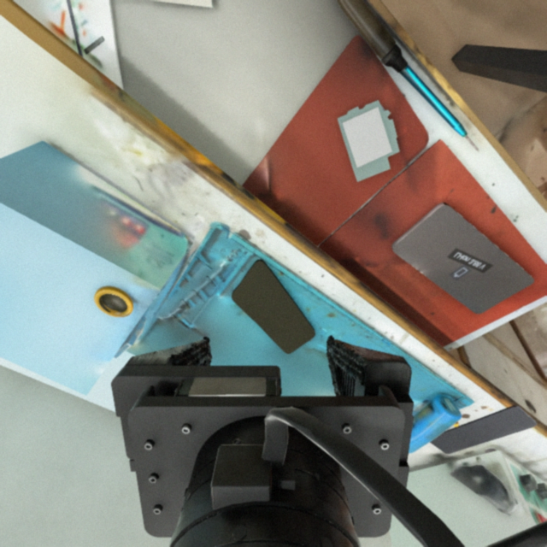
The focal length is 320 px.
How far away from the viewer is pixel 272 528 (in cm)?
7.8

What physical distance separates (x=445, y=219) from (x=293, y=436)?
0.31m

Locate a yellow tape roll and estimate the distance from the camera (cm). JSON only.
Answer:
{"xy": [110, 305], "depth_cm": 28.1}

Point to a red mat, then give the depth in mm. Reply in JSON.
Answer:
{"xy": [297, 164], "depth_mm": 322}

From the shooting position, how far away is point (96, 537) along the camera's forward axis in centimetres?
45.7

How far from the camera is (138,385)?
0.13 m

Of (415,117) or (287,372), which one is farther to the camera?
(287,372)

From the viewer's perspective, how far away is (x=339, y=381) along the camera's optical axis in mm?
190

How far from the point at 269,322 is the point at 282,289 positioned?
0.187 feet

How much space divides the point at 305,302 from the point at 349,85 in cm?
22.5

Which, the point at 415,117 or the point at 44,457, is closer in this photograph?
the point at 415,117

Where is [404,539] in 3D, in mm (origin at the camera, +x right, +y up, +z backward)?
(235, -478, -567)

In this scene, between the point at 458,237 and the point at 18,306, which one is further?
the point at 458,237

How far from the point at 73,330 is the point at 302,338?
25.3 cm

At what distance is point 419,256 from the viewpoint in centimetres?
37.0

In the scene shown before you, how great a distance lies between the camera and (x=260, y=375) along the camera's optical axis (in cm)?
13.1

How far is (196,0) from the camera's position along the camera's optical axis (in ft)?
0.80

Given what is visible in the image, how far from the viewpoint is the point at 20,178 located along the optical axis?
24.3 centimetres

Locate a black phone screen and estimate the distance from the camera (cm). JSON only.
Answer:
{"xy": [261, 290], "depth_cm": 36.1}

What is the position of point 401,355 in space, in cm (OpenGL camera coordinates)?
(17.0, -10.8, -41.9)

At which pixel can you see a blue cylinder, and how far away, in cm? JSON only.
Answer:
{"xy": [427, 425], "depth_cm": 46.5}
